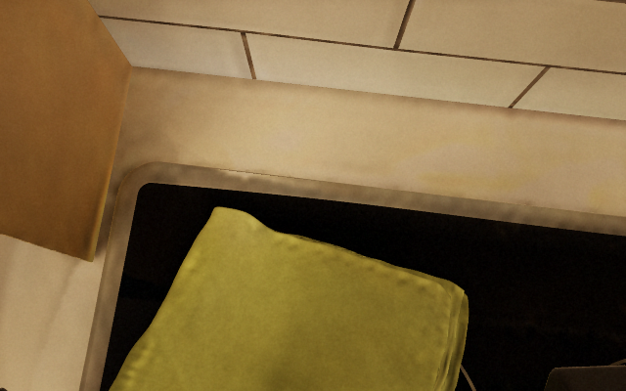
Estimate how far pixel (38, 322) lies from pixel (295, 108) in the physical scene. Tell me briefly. About 11.5 cm apart.
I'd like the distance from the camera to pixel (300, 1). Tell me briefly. Maybe 15.9 cm.
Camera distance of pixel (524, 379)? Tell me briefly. Estimated at 18.5 cm.
